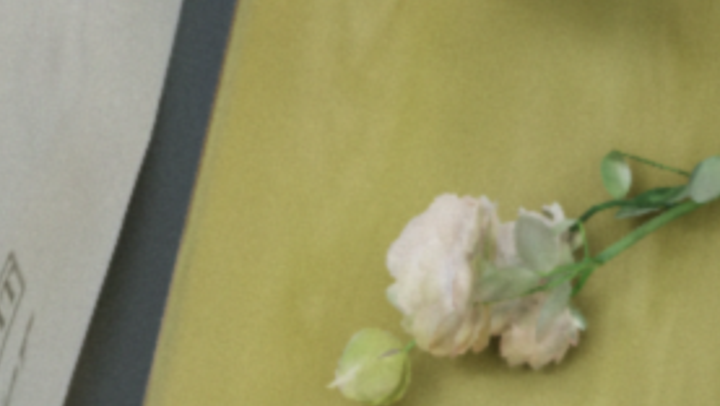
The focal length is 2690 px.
Point (x=640, y=50) from the pink peony spray at (x=453, y=279), distance in m? Digits only.
=> 0.20
So how far is point (x=297, y=196) from point (x=700, y=71) in m? Digits only.
=> 0.19
Please tell me the depth of the pink peony spray at (x=453, y=279) as seen from the camera. Report lengths in m. Digits only.
=> 1.10
Let me know the depth of point (x=245, y=347). Report lengths in m. Digits only.
=> 1.19
camera to point (x=700, y=71) distance pls
Report lengths in m. Digits only.
=> 1.24
Please report the distance between the lens and point (x=640, y=50). Report lengths in m. Digits only.
=> 1.25
What is the distance between point (x=679, y=344) and point (x=666, y=232), measured point to point in m? Digits only.
=> 0.06
What is the distance between the camera and point (x=297, y=196) in m? Digits only.
=> 1.23
